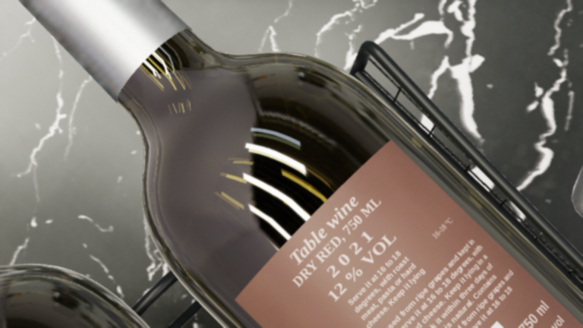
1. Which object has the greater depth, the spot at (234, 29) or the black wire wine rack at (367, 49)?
spot at (234, 29)
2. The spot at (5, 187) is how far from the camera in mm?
573
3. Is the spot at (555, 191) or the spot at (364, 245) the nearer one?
spot at (364, 245)
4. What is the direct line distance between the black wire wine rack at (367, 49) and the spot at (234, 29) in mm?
164
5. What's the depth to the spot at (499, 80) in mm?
593
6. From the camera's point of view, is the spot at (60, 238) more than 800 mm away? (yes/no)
no
